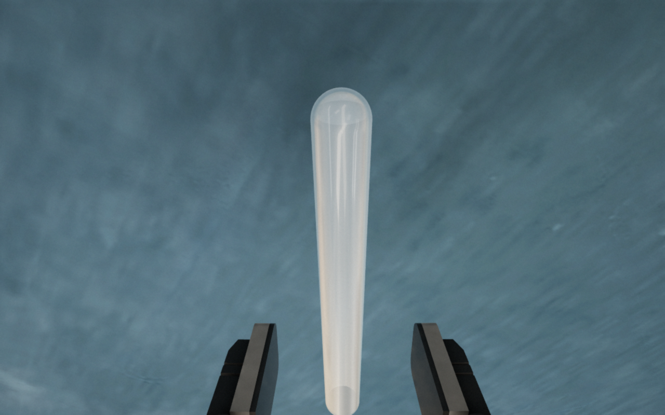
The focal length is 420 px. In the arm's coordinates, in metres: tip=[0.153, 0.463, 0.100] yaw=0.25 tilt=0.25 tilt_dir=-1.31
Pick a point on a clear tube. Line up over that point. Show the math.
Clear tube: at (346, 191)
Spot straight below the gripper: (342, 267)
Offset right in the image ~ 0.001 m
Offset up in the image ~ 0.039 m
Image right, in the arm's axes = (cos(yaw), sin(yaw)) = (cos(0.25), sin(0.25)) = (0.969, 0.247)
Image up, in the arm's axes = (-sin(yaw), cos(yaw)) = (-0.247, 0.969)
Move = offset right * image right + offset up * image up = 0.001 * (0.969, 0.247) + 0.039 * (-0.247, 0.969) = (-0.009, 0.038) m
Target = tip + move = (0.153, 0.463) + (-0.009, 0.038) = (0.144, 0.501) m
Length of the move = sqrt((-0.009)**2 + 0.038**2) = 0.039 m
Lined up before the move (within 0.02 m)? 0.039 >= 0.02, so no
